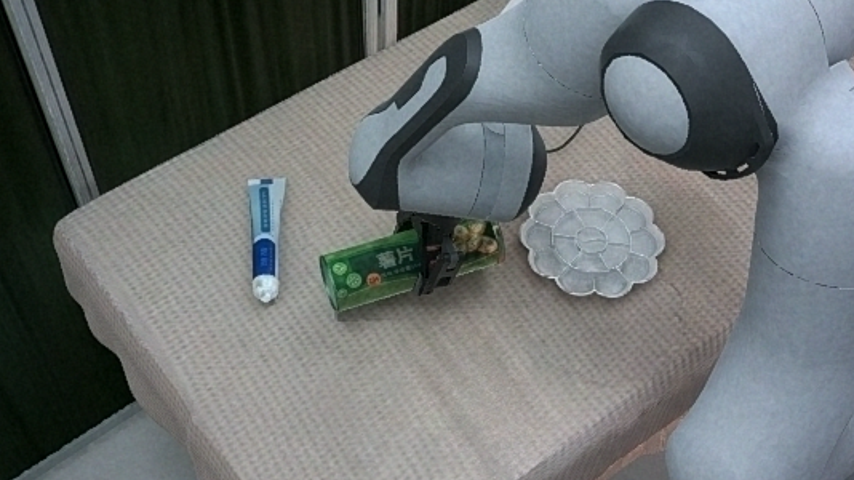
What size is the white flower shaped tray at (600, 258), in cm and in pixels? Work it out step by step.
Physical size: about 17.9 cm
Opposite edges: (520, 234), (665, 242)
Size in pixels = sqrt((665 - 520)^2 + (242 - 234)^2) = 145 px
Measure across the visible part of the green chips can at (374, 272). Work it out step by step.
Physical size: about 6.6 cm
Opposite edges: (366, 243), (382, 299)
Size in pixels = sqrt((382 - 366)^2 + (299 - 243)^2) = 58 px
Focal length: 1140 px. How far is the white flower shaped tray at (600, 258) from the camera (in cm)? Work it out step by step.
Depth = focal length * physical size / size in pixels = 1140 * 17.9 / 145 = 140.7 cm
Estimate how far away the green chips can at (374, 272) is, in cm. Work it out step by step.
Depth = focal length * physical size / size in pixels = 1140 * 6.6 / 58 = 129.7 cm
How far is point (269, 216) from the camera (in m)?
1.406
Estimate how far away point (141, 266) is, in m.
1.382
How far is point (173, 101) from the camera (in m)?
1.613
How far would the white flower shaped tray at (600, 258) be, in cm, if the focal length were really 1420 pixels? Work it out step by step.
Depth = focal length * physical size / size in pixels = 1420 * 17.9 / 145 = 175.3 cm
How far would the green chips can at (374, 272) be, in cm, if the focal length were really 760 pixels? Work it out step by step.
Depth = focal length * physical size / size in pixels = 760 * 6.6 / 58 = 86.5 cm
